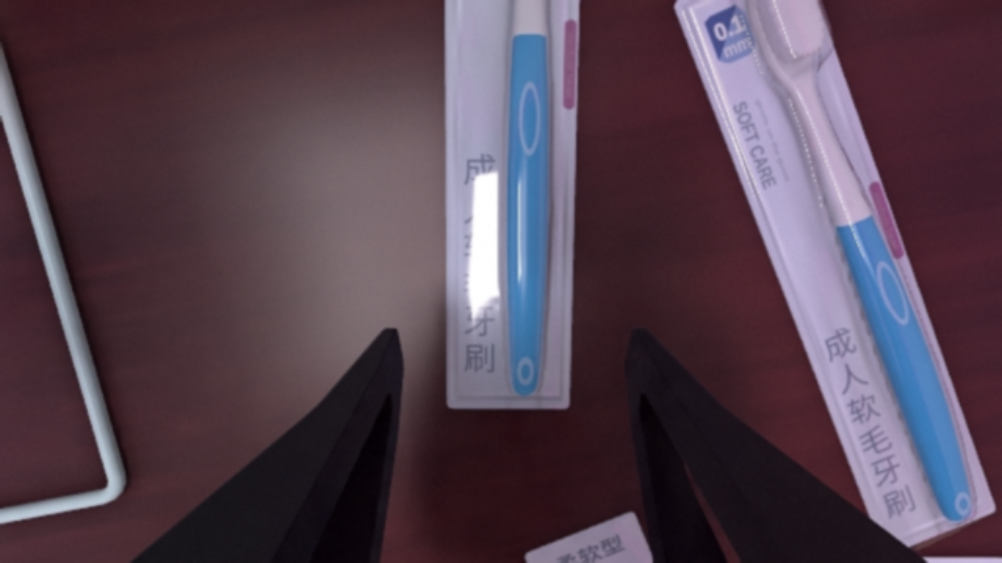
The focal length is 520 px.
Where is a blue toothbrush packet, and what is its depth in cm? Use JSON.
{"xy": [537, 58], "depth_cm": 14.9}
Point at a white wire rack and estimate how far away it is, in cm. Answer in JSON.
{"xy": [16, 129], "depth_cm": 15.6}
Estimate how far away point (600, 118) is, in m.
0.162
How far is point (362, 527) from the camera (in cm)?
10.5
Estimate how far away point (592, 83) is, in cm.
16.1
